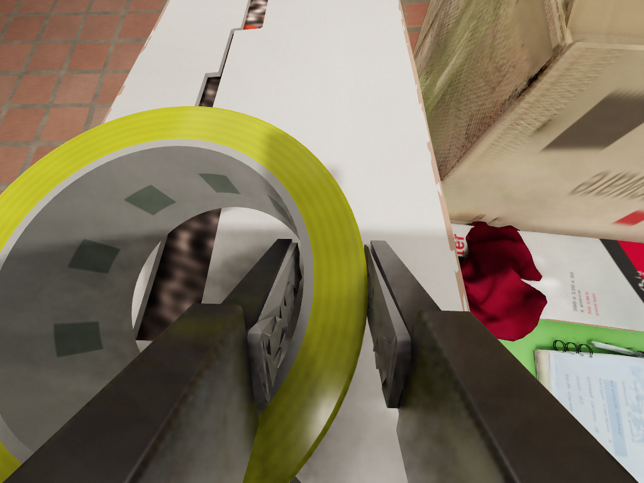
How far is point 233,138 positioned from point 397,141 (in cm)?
11.7

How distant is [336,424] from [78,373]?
3.59 inches

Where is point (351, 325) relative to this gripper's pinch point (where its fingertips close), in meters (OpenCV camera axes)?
(0.004, 0.012, -0.020)

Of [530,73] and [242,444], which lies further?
[530,73]

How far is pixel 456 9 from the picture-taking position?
288mm

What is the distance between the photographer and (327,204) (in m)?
0.061

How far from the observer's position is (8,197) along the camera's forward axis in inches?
2.57

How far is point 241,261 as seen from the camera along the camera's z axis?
12.8 centimetres

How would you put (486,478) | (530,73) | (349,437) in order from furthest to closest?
(530,73), (349,437), (486,478)

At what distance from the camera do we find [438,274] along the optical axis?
117 millimetres

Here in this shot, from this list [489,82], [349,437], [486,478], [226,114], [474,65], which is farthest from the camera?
[474,65]

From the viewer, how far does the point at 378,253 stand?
6.0cm

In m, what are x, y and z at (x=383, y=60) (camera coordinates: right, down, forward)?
(0.049, -0.144, 0.183)

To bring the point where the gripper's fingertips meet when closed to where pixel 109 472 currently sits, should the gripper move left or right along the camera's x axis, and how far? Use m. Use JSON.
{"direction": "left", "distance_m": 0.017}

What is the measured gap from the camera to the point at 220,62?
20.0cm

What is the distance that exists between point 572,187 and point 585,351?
0.890ft

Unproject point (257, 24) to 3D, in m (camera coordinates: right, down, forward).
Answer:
(-0.064, -0.217, 0.231)

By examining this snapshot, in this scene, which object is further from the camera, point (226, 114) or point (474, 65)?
point (474, 65)

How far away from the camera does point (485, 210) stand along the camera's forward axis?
34.7 cm

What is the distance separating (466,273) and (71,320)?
0.369m

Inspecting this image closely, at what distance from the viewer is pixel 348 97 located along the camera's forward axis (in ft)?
0.560

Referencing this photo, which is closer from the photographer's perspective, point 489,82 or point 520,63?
point 520,63

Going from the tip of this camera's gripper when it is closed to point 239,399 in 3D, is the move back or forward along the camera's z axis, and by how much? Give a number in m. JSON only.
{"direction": "back", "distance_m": 0.040}

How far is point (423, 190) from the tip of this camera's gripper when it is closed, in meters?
0.093

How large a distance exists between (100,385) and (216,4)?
1.107 ft

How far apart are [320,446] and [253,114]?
202 millimetres

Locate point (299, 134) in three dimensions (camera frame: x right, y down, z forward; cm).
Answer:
(-1.6, -7.4, 16.1)
